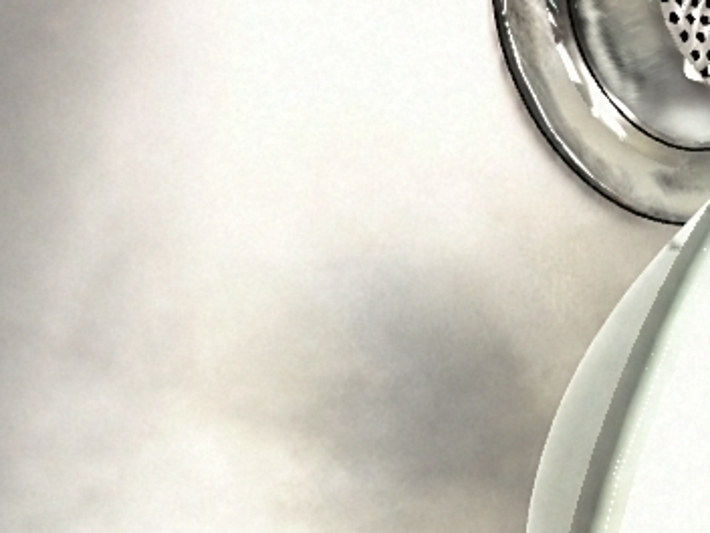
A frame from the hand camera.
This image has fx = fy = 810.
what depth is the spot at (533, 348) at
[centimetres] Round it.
The estimated depth of the spot at (533, 348) from the camera is 18 centimetres.
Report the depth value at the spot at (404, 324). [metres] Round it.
The range from the camera to the spot at (404, 324) is 0.17 metres.
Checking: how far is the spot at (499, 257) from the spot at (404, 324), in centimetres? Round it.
The straight-line distance between the spot at (499, 257) and the spot at (404, 324) is 3 centimetres.
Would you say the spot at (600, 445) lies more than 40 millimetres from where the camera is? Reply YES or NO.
YES
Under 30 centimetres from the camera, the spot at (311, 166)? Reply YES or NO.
YES
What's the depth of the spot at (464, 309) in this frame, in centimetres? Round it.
From the viewpoint of this photo, the spot at (464, 309) is 18 centimetres away.
